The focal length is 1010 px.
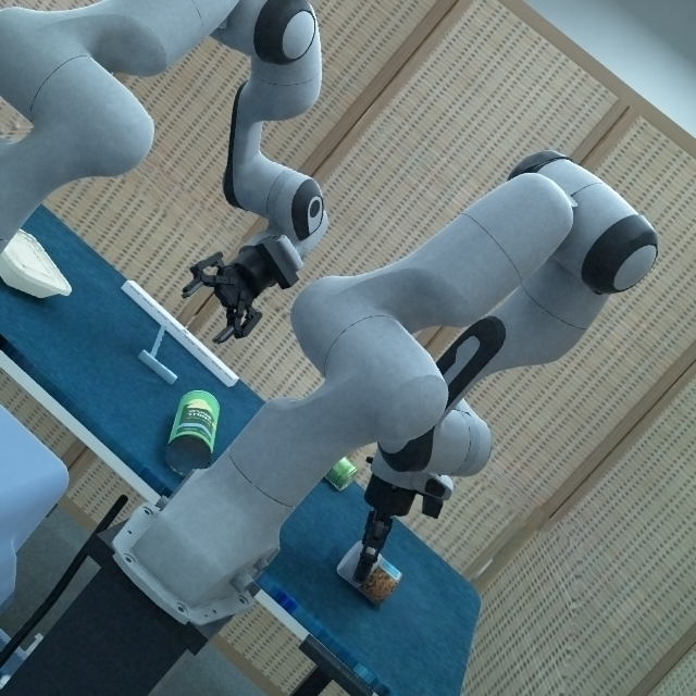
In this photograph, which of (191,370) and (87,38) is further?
(191,370)

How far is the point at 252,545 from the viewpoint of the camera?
1.174 metres

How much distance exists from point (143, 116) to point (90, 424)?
46.0 centimetres

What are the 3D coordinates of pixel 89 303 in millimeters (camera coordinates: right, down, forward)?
(-471, -80, 1851)

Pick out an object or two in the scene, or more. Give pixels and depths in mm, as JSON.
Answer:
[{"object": "long white box", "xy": [218, 365], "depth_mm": 2022}]

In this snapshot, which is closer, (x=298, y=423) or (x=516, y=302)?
(x=298, y=423)

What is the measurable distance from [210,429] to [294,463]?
391 millimetres

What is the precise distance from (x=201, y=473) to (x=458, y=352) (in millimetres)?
388

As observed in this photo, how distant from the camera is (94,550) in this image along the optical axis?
1125 millimetres

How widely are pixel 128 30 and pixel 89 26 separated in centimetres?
4.7

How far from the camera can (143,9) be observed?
1.263 m

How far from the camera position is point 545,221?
1.158 meters

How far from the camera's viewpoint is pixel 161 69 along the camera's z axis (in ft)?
4.300

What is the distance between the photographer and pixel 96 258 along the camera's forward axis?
2131mm

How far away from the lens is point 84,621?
1.210 meters

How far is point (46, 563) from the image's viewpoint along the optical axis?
7.942 feet

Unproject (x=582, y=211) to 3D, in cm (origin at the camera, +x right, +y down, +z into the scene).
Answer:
(28.1, -16.4, 121.6)

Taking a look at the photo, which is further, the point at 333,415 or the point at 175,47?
the point at 175,47
